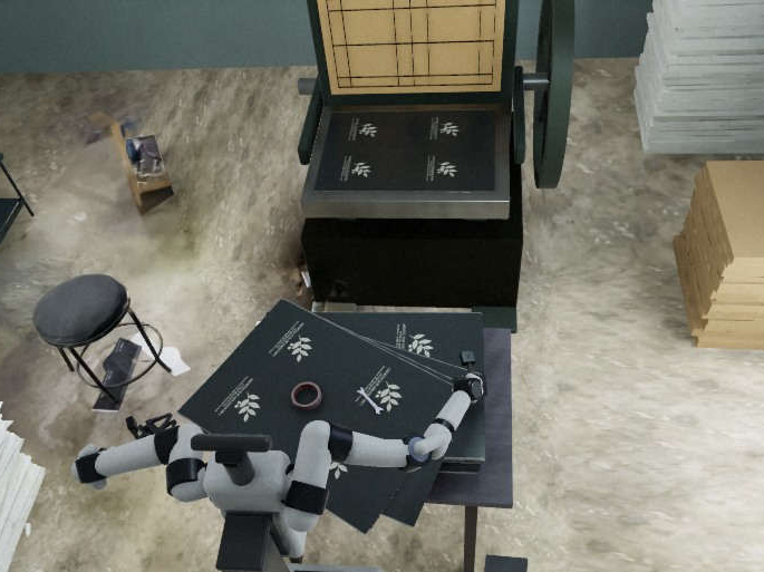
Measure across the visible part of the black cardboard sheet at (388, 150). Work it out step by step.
Physical size ≈ 74.7 cm
Edges: (323, 150), (495, 150)
Size in the image = 495 − 323 = 172 px
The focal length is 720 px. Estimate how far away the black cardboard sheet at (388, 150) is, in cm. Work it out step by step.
Depth = focal length × physical size / size in the image = 720 × 74.7 / 172 = 312.7 cm
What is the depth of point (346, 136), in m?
3.24
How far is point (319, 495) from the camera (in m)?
1.66
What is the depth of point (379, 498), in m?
2.06
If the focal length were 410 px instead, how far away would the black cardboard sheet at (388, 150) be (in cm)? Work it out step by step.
Depth = focal length × physical size / size in the image = 410 × 74.7 / 172 = 178.1 cm
